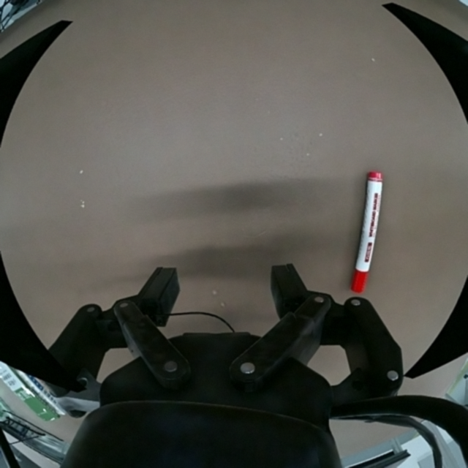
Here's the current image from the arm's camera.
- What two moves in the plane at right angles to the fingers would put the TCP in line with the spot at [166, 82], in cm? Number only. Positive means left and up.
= [+6.5, +17.4]
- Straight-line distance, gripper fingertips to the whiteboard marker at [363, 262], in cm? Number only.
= 16.8
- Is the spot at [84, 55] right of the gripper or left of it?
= left
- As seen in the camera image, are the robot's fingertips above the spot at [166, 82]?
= no
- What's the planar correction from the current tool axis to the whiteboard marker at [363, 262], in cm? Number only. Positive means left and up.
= [-15.5, -2.1]
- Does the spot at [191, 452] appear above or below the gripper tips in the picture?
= below
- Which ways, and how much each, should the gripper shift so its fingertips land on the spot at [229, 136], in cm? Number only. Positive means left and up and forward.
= [-0.2, +11.1, +7.4]
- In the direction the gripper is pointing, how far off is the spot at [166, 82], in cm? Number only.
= 7.3
